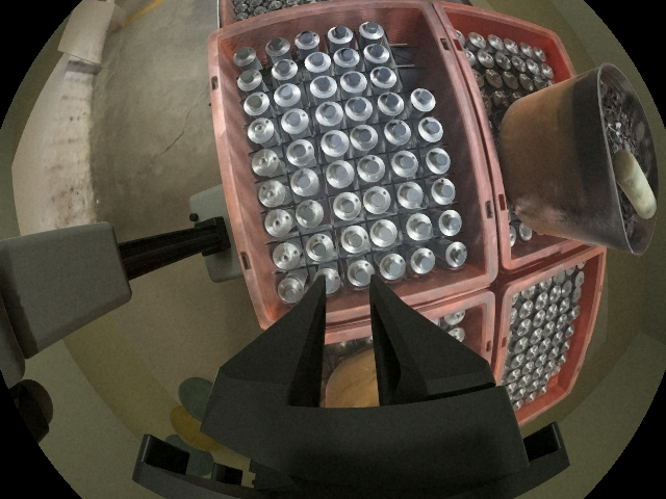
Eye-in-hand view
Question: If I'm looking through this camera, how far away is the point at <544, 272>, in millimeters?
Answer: Close to 253mm.

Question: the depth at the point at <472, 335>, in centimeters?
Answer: Its depth is about 30.7cm.

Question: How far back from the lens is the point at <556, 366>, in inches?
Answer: That's 13.7in.

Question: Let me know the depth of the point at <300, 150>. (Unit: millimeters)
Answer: About 255mm from the camera.

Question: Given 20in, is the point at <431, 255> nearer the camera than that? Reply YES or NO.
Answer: YES

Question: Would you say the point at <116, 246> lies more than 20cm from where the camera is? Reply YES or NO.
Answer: YES

